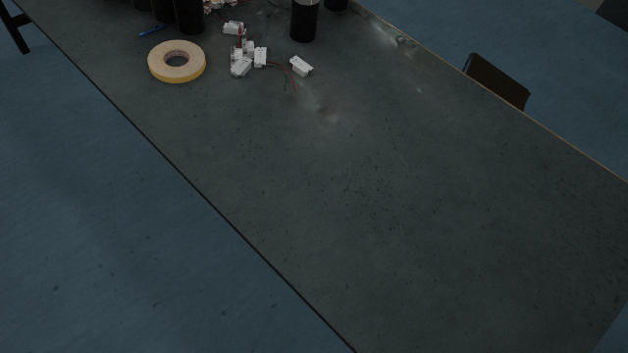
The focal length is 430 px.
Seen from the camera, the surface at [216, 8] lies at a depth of 1.70 meters.
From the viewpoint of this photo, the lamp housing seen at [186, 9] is 1.50 meters away.
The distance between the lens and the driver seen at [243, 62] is 1.51 meters.
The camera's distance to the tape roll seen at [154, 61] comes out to 1.47 meters.
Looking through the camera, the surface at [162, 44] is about 1.52 meters away.
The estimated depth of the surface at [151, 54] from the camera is 1.49 meters.
